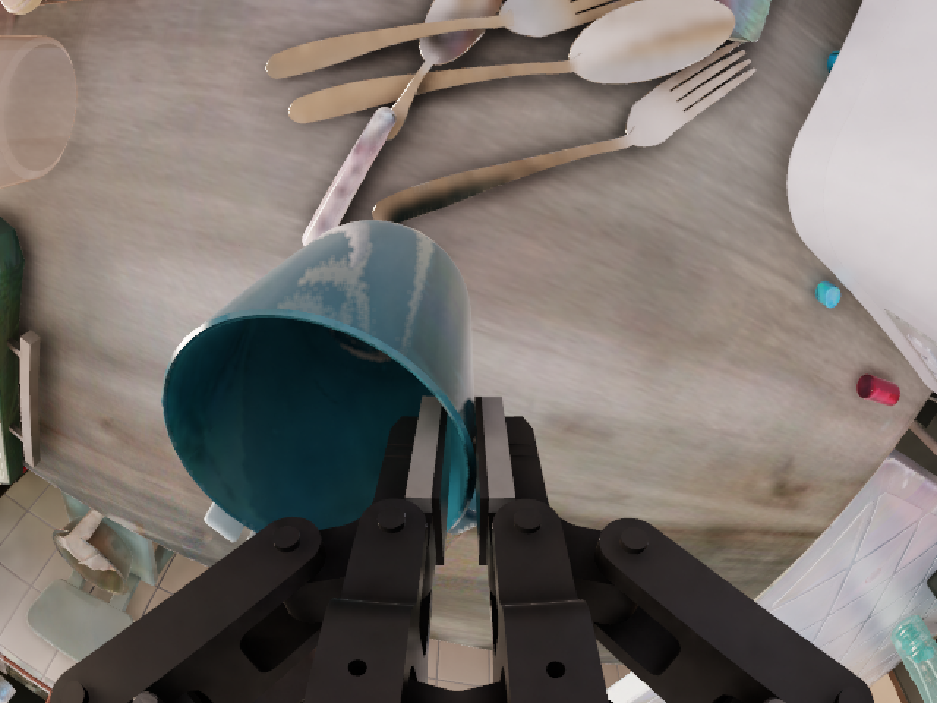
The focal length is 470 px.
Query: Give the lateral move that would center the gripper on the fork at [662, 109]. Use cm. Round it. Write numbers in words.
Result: right by nine centimetres
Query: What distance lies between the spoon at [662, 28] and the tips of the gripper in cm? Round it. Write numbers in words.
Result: twenty centimetres
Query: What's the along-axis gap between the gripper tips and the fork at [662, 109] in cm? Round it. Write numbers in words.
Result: thirteen centimetres
